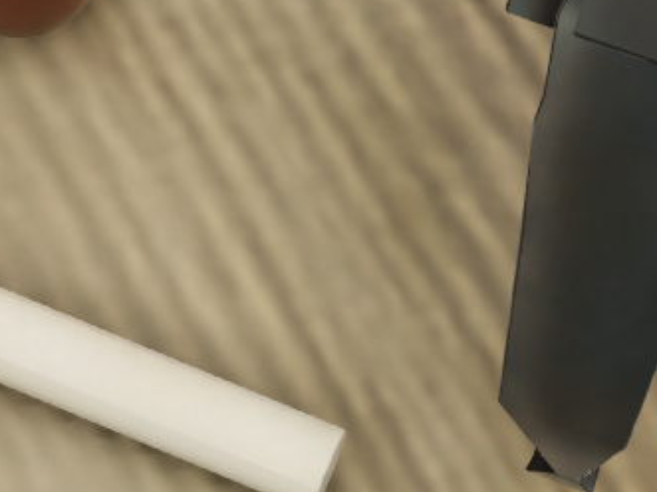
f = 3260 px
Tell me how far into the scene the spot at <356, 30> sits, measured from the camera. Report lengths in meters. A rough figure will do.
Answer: About 0.35 meters.
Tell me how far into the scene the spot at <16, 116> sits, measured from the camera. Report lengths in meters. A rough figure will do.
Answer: About 0.34 meters.
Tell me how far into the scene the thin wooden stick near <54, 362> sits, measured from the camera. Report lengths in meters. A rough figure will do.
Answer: About 0.32 meters.
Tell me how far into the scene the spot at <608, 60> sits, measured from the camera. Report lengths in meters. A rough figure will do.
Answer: About 0.26 meters.
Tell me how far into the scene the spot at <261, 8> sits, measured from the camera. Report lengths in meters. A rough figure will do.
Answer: About 0.35 meters.
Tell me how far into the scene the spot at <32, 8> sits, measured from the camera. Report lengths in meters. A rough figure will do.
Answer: About 0.34 meters.
